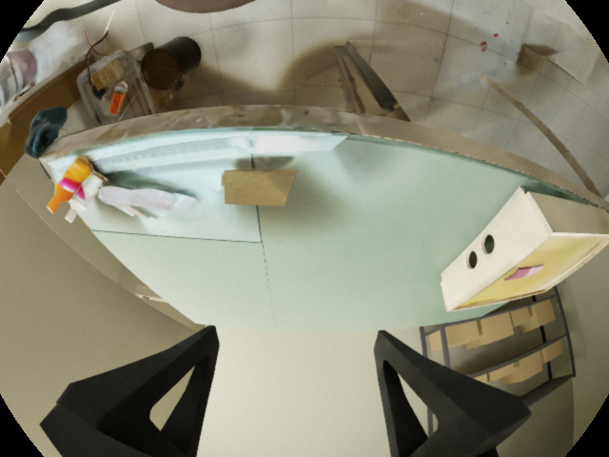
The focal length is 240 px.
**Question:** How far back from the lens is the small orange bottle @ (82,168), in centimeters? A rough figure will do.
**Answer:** 16 centimetres

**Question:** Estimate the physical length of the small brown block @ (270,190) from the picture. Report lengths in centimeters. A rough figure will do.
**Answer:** 6 centimetres

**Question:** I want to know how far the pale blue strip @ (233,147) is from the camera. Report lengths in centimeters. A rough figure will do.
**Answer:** 17 centimetres

